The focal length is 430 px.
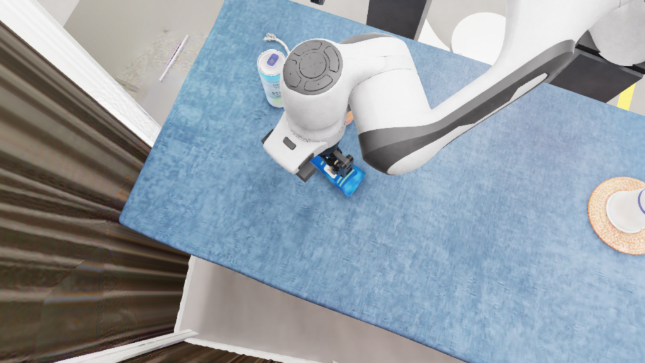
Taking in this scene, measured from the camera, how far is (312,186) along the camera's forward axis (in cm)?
88.3

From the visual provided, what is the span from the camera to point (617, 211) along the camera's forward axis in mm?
828

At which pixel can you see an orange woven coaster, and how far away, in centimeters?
(635, 240), 84.0 centimeters

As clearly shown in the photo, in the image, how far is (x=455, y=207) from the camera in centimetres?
86.8

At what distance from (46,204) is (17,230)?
66mm

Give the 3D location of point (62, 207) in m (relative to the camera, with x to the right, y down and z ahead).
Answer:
(-0.445, 0.045, 0.735)

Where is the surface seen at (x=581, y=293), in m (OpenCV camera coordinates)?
(0.496, 0.215, 0.822)

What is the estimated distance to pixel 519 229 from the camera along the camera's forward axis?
85.5 centimetres

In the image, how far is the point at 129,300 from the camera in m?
1.034

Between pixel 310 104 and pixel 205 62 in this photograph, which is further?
pixel 205 62

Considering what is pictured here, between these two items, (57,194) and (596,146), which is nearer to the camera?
(57,194)

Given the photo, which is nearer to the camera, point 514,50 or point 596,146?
point 514,50

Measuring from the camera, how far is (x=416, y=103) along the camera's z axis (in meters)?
0.513

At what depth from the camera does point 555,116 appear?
91.4cm

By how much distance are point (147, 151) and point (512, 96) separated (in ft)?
2.695

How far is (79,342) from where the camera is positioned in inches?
33.52

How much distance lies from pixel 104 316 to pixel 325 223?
0.525 m

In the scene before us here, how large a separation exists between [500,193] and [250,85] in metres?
0.575
